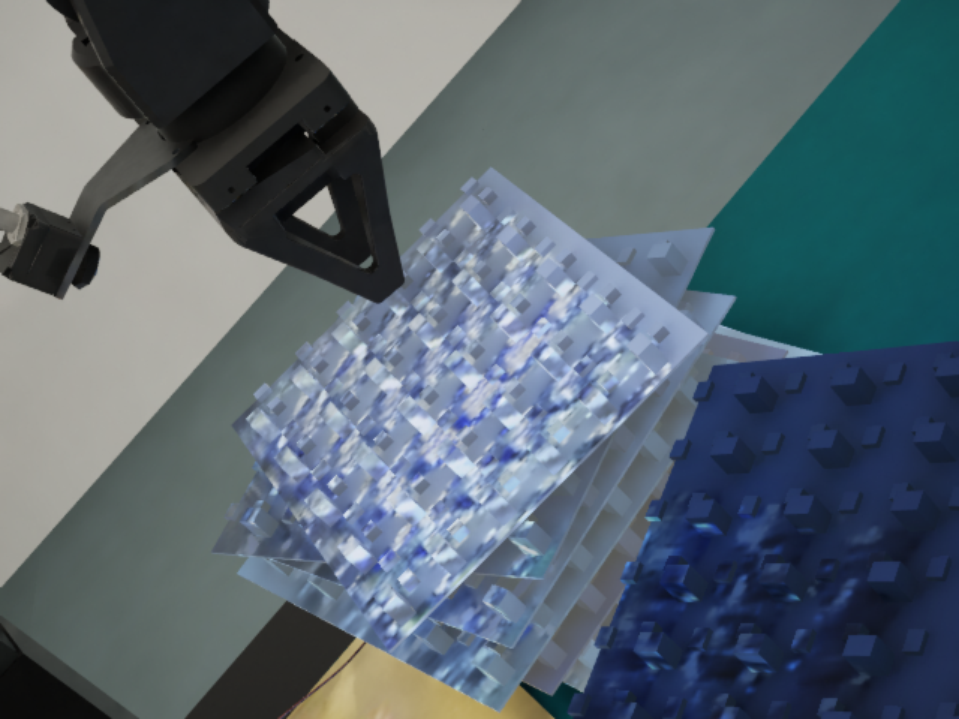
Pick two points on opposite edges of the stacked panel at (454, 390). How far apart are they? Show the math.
Actual span ≈ 15.4 cm
Edges: (308, 537), (597, 248)
Span in the image = sqrt((597 - 308)^2 + (537 - 248)^2) = 409 px
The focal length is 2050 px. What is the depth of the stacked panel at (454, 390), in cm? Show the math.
Distance from the camera = focal length * actual span / span in the image = 2050 * 15.4 / 409 = 77.2 cm
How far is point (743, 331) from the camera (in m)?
0.821
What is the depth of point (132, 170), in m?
0.761
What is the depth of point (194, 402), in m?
2.631
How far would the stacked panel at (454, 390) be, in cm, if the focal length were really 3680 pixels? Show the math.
Distance from the camera = focal length * actual span / span in the image = 3680 * 15.4 / 409 = 138.6 cm
